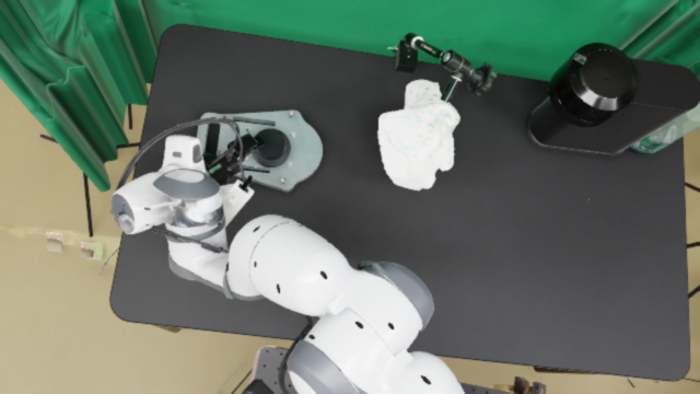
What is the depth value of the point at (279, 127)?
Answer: Estimated at 5 feet.
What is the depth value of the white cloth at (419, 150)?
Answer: Estimated at 4 feet.
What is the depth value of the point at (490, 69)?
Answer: Estimated at 5 feet.
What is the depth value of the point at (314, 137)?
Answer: Estimated at 5 feet.
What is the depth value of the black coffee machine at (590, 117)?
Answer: Estimated at 4 feet.
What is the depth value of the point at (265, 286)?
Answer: Estimated at 3 feet.
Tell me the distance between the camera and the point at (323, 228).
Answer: About 5 feet.
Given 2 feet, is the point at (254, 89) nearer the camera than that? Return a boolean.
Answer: False
